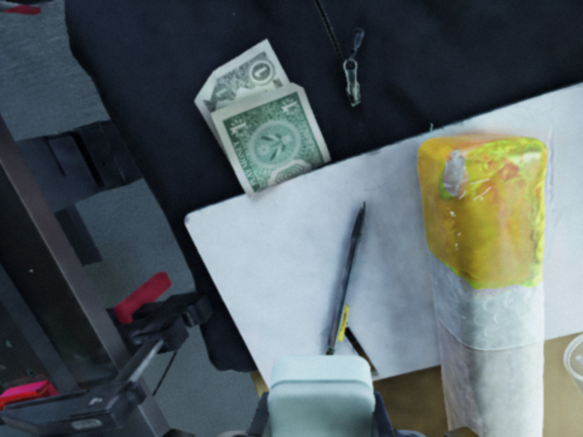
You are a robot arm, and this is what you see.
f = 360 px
Question: How far does the camera sit from the folded banknote at (265, 137)? Use m. Number only.
Answer: 0.254

Question: Work out how far the long wrapped roll at (505, 345) is from the camera's viewpoint. Use m. Number only.
Answer: 0.219

Question: So which is further, the point at (506, 120) or the writing utensil at (335, 336)?
Answer: writing utensil at (335, 336)

Question: Say the depth of the point at (22, 421). Use m. Number only.
Answer: 0.238

Question: What distance separates the point at (577, 331) from the camera? Use m. Number only.
Answer: 0.280

Question: Does the point at (323, 349) appear deeper in the image than the point at (517, 142)? Answer yes or no.
Answer: yes

Question: Depth of the point at (474, 363) from the viewer? Use m. Number only.
Answer: 0.228

Question: Estimate the camera's range to the point at (447, 85). Use m. Number only.
Answer: 0.237

